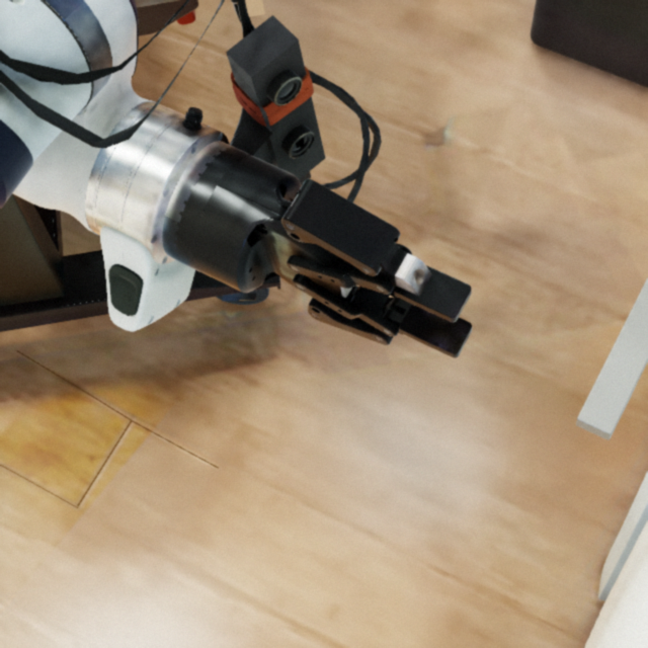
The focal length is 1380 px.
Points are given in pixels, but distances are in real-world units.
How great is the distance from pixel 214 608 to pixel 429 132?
2.366 feet

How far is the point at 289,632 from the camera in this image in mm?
1645

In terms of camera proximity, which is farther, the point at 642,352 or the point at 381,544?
the point at 381,544

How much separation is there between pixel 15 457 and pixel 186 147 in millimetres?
1056

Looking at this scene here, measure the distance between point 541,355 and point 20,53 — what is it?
1160mm

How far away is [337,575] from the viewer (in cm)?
167.0

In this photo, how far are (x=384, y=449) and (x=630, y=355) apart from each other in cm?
99.3

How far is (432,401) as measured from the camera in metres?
1.76

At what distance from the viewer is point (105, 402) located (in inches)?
70.21

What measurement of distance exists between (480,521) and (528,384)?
193mm

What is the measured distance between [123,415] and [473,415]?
0.45 m

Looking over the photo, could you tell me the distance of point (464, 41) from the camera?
6.522 feet

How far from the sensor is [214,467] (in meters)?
1.74

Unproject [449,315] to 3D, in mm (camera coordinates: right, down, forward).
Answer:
(67, -5, 744)

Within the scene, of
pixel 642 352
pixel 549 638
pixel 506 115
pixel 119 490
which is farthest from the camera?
pixel 506 115

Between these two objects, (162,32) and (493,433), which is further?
(162,32)

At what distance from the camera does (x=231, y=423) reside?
1.76 m

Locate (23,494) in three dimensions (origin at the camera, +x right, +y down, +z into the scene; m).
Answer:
(-0.378, 0.215, 1.737)

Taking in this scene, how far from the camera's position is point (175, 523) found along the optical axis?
170.9 centimetres

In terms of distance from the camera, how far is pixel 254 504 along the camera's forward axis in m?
1.71

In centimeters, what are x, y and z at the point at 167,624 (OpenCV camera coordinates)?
(-18.8, 36.0, 165.7)

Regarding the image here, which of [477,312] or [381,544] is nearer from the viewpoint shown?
[381,544]

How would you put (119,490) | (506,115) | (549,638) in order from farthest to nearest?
(506,115) > (119,490) > (549,638)
